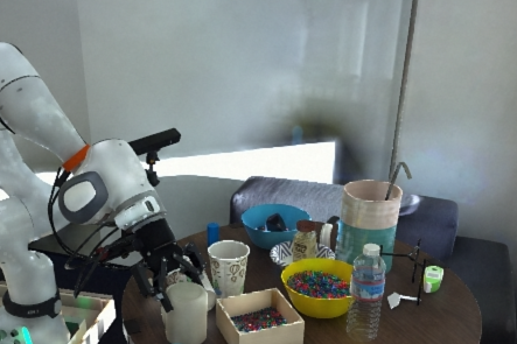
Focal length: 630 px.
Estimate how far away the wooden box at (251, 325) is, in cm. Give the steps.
True size ≈ 16.2 cm
Edges: (220, 331), (300, 316)
Size in the image = √((300 − 220)² + (331 − 316)²) = 81 px
Distance = focal length × true size / size in the image = 630 × 16.2 / 81 = 126.0 cm
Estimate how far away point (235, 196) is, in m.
2.74
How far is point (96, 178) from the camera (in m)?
1.18
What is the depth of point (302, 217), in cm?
162.0
